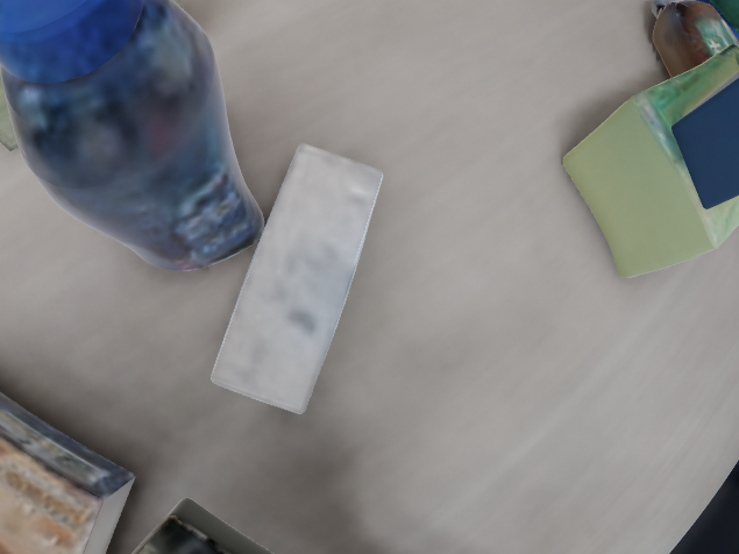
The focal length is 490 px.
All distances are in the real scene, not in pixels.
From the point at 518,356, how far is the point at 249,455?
0.148 metres

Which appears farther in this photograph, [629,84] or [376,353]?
[629,84]

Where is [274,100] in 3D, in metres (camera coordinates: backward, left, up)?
(-0.257, 0.053, 0.098)

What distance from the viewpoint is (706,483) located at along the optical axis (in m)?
0.267

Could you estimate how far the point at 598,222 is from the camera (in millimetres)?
278

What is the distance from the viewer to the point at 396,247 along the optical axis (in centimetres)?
25.5

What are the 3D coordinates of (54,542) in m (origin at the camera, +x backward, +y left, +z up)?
(-0.156, 0.127, -0.117)

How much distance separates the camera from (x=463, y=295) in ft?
0.844

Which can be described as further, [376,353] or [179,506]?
[376,353]

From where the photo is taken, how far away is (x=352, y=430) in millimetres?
236

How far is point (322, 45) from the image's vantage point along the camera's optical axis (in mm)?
269

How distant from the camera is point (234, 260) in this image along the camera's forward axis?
0.785ft

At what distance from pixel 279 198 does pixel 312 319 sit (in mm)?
48

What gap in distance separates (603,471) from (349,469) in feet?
0.496

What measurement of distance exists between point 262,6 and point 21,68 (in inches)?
8.82

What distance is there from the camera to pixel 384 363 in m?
0.244

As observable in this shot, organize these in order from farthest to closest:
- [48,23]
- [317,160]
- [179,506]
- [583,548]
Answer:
[583,548] → [317,160] → [179,506] → [48,23]
